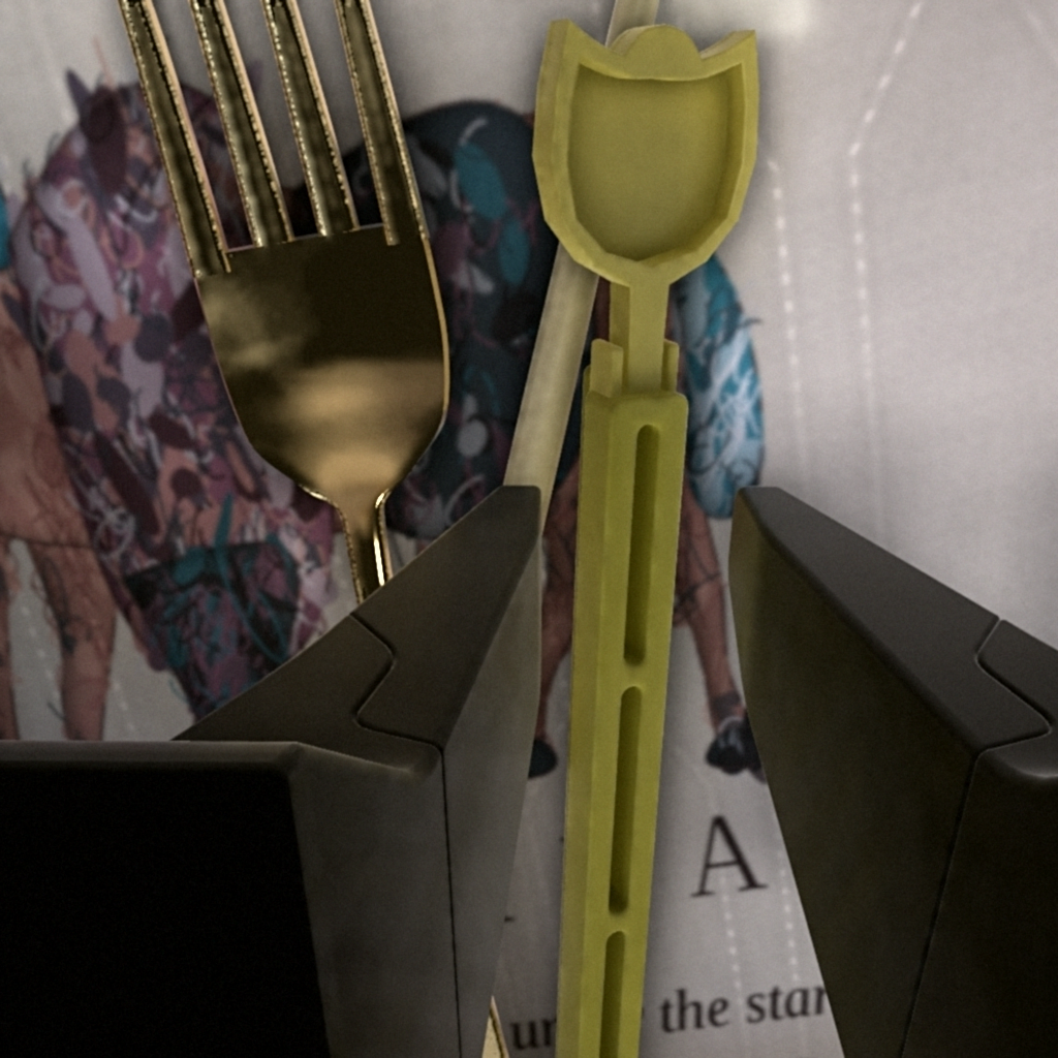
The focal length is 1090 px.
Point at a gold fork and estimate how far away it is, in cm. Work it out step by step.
Pixel: (321, 343)
Edges: (202, 312), (430, 250)
Apparent size = √((430 − 202)² + (312 − 250)²) = 236 px
True size ≈ 2.6 cm
Distance from the camera = focal length × true size ÷ apparent size = 1090 × 2.6 ÷ 236 = 12.0 cm
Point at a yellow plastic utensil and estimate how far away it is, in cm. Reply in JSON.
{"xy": [612, 165], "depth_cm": 10.7}
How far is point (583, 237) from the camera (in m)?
0.105
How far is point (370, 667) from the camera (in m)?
0.068
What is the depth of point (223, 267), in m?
0.115
